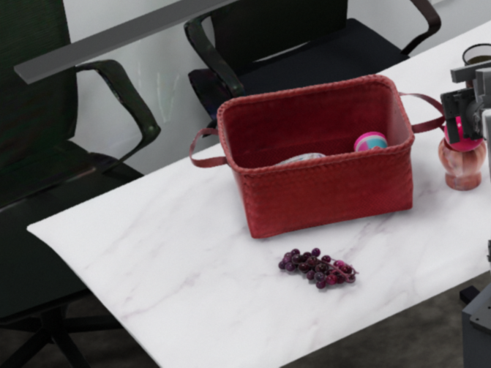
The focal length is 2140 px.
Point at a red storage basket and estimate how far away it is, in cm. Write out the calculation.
Pixel: (366, 107)
Edge pixels: (307, 86), (334, 223)
Size in the image = sqrt((334 - 307)**2 + (223 - 86)**2) = 140 px
Physical size ~ 29.4 cm
Distance from the camera = focal length * physical size / size in the image = 2140 * 29.4 / 140 = 449.4 cm
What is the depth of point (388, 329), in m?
5.08
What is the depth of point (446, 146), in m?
4.32
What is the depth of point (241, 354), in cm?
397.2
